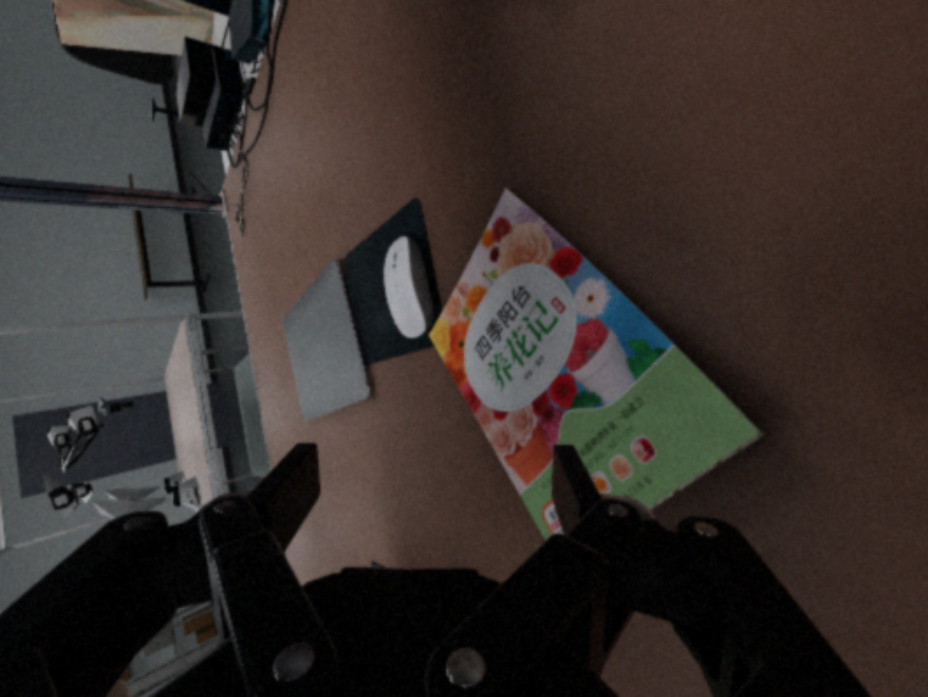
Which direction along each gripper axis, and how far, to get the fingertips on the white computer mouse at pixel (412, 298)? Give it in inches.
Answer: 1.9 in left, 1.4 in up and 10.7 in forward.
Does the end effector need a leftward or rightward shift to align with the floral book at pixel (580, 387)?
Answer: Right.
move needed by the fingertips to reach the spot at (862, 310), gripper frame
Give it in inches.
Answer: 7.6 in right, 2.1 in up and 1.6 in forward.
Looking at the image, is the spot at (869, 225) situated on the gripper's left or right?
Answer: Right.
What planar move lines the claw up with the spot at (858, 77), no forward motion? Give it in inches.
Answer: 7.3 in right and 6.1 in up.
Could you estimate how far the spot at (858, 77) is from the camera? Give it in inches.
Answer: 7.0 in.
Along the gripper's pointing direction, would the floral book at pixel (580, 387) lie beyond a 8 in advance? Answer yes or no.
Answer: No.
